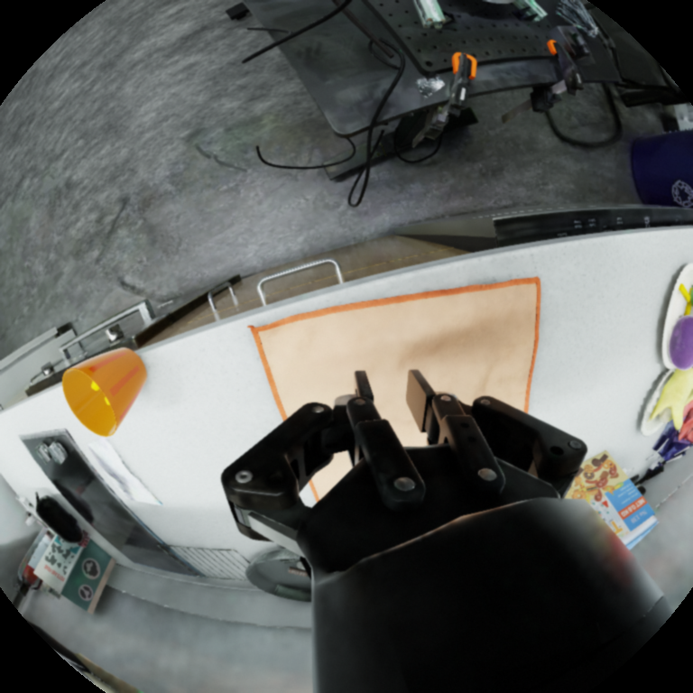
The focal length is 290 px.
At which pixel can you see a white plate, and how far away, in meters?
[672, 317], 0.244 meters

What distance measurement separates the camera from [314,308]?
0.247 metres

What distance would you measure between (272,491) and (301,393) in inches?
8.14

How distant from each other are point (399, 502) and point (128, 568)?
3.710 ft

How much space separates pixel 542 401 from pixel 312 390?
0.274m

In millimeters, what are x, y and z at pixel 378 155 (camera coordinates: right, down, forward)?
(109, -652, 842)

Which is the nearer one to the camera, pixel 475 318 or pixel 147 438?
pixel 475 318

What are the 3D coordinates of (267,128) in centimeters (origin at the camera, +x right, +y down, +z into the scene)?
(-29.9, -82.4, 85.6)

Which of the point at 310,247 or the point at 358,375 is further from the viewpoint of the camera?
the point at 310,247

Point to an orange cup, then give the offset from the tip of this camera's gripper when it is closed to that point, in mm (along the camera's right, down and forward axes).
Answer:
(105, 370), offset (-248, -1, 31)

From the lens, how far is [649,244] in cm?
21.0

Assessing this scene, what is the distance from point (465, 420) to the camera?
101mm

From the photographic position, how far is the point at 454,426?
0.098m

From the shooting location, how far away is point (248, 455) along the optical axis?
0.088 m

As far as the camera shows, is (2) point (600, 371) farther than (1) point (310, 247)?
No

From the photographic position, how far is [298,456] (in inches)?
3.98

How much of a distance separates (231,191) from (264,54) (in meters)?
0.630

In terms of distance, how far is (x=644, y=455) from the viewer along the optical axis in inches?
14.95

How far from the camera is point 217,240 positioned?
1.031 meters
